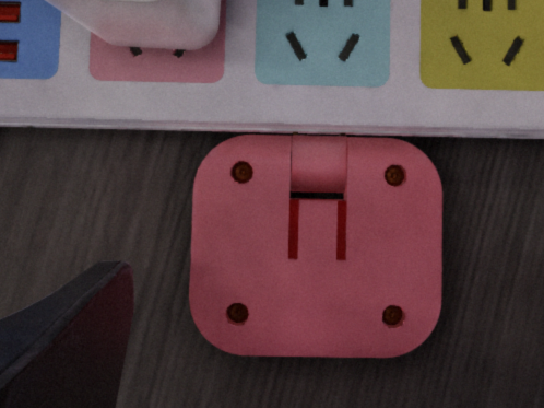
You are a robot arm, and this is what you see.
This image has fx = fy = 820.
What's the move from fingertips to the point at (487,120), per gripper axis? Round it.
4 centimetres to the right; 4 centimetres up; 3 centimetres forward
How much higher or lower than the tool line is the point at (179,109), as seen by the wrist camera? Round it.
4 centimetres up
How distant is the flat pink adapter at (253,298) from the gripper fingertips? Round it.
4 centimetres
Is the point at (179,109) left or right of the robot hand?
left
